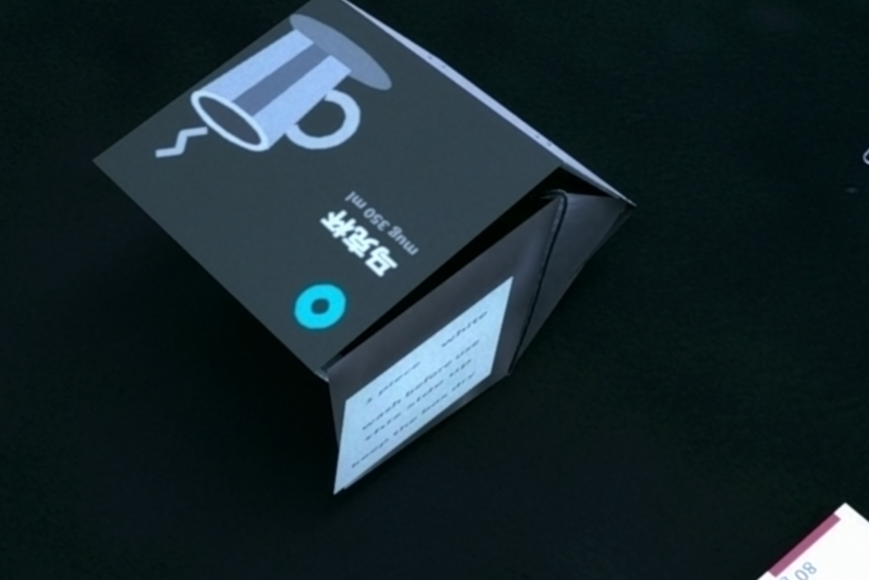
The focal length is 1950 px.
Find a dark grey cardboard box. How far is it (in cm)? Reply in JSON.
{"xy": [301, 166], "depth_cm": 60.2}
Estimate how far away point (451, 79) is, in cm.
62.2
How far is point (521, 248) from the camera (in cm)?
62.1
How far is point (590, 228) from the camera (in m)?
0.663
